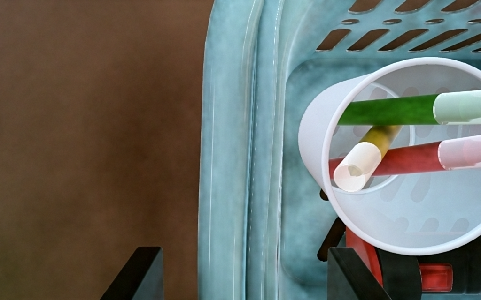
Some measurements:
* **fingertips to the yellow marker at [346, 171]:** right 0.046 meters, up 0.021 meters and forward 0.056 meters
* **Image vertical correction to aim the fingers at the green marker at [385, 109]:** up
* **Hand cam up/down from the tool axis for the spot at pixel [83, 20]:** up
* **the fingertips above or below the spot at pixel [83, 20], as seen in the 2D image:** below
